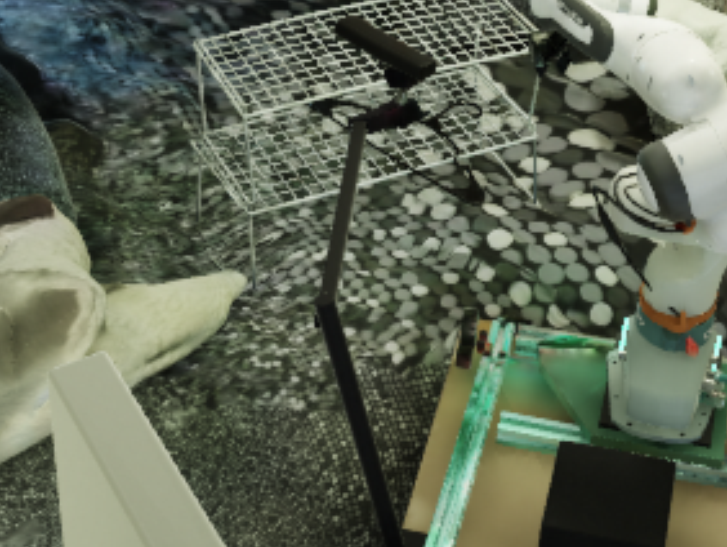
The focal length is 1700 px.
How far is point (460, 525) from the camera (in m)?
2.444
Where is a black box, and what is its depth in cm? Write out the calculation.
Position in the image: (601, 525)
Edges: (544, 512), (667, 537)
Apparent size = sqrt((667 - 544)^2 + (537 - 512)^2) = 126 px
Actual size: about 16.9 cm
Distance from the camera = focal length * actual size / apparent size = 1700 * 16.9 / 126 = 228.0 cm
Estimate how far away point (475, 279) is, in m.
2.913
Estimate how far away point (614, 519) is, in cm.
231.7
